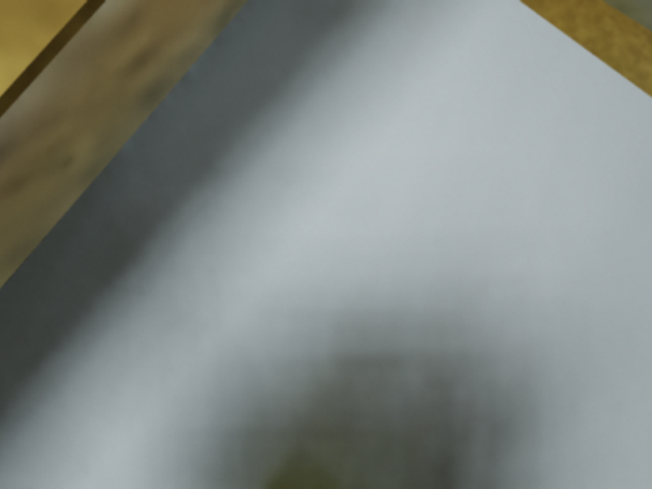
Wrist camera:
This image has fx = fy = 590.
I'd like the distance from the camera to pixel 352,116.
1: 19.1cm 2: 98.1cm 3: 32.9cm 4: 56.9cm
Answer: 1
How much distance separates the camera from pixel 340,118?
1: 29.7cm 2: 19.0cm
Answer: 2
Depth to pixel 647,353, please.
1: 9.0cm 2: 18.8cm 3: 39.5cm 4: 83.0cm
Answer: 2
